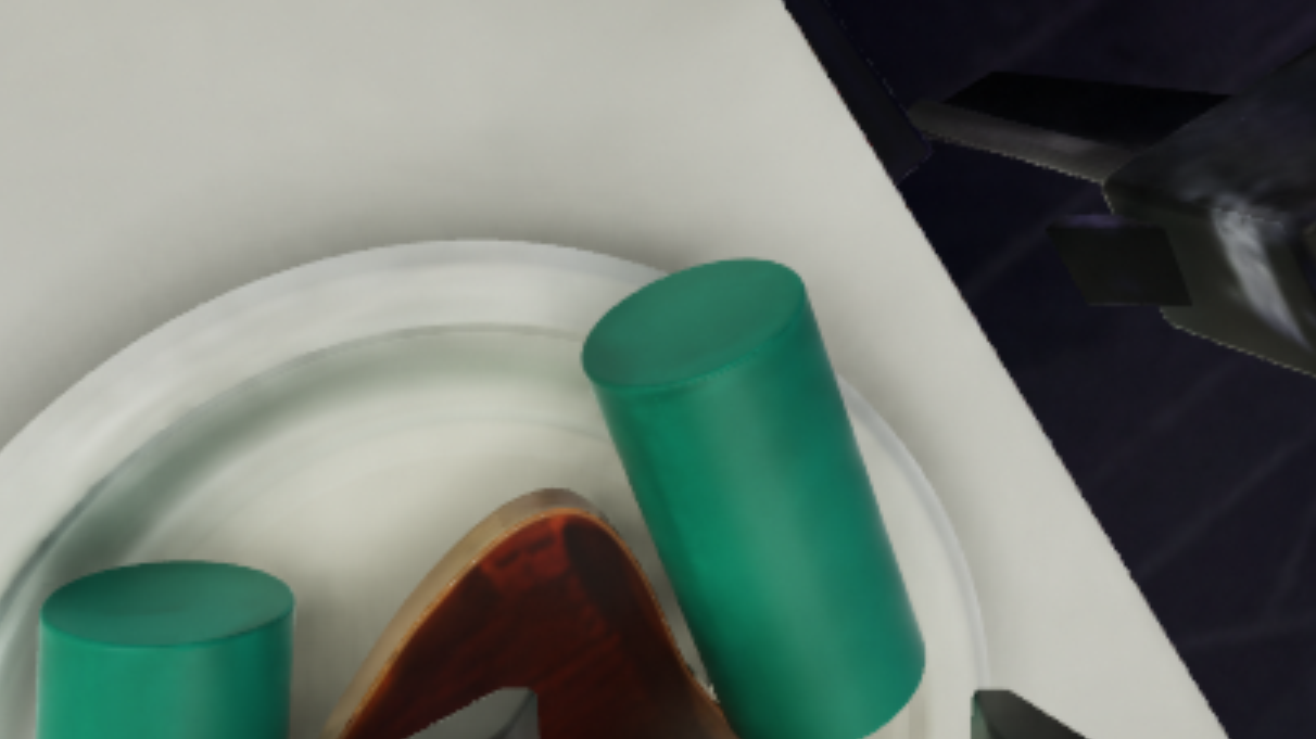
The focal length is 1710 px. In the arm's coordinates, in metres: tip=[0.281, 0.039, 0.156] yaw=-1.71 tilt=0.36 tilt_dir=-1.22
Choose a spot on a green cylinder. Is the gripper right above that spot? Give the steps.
Green cylinder: at (682, 415)
Spot straight below the gripper: (620, 522)
Offset right in the picture ≈ -0.002 m
Offset up in the picture ≈ 0.027 m
Picture right, in the arm's axes = (cos(yaw), sin(yaw)) = (cos(-1.71), sin(-1.71)) = (-0.139, -0.990)
Picture up, in the arm's axes = (-sin(yaw), cos(yaw)) = (0.990, -0.139)
Move = offset right × picture right + offset up × picture up = -0.002 × (-0.139, -0.990) + 0.027 × (0.990, -0.139) = (0.027, -0.002) m
Target = tip + move = (0.281, 0.039) + (0.027, -0.002) = (0.308, 0.037) m
Length of the move = √(0.027² + (-0.002)²) = 0.027 m
Lined up (within 0.02 m)? 0.027 ≥ 0.02, so no
